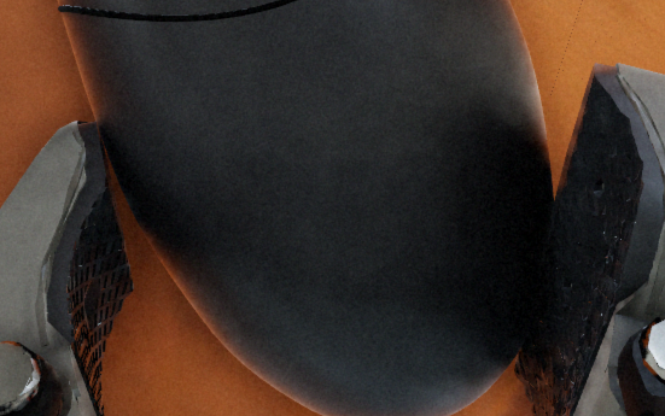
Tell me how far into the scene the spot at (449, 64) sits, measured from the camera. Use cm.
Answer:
10.8 cm
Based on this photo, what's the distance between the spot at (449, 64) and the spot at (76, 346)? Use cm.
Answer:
5.4 cm
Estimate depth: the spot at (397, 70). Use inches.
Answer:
4.2 in
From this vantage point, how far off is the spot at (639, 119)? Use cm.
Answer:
9.1 cm
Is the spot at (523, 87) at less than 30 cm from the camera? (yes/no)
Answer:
yes
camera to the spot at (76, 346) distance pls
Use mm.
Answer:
97 mm
